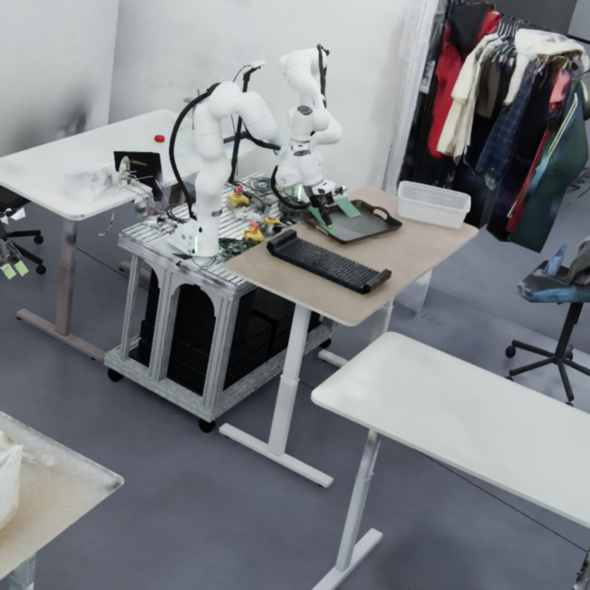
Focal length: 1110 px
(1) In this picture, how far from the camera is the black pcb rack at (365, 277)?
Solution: 438 cm
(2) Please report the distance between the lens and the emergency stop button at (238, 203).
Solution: 504 cm
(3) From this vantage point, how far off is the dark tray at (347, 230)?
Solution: 478 cm
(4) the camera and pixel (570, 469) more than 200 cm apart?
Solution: yes
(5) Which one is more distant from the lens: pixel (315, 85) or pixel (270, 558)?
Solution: pixel (315, 85)
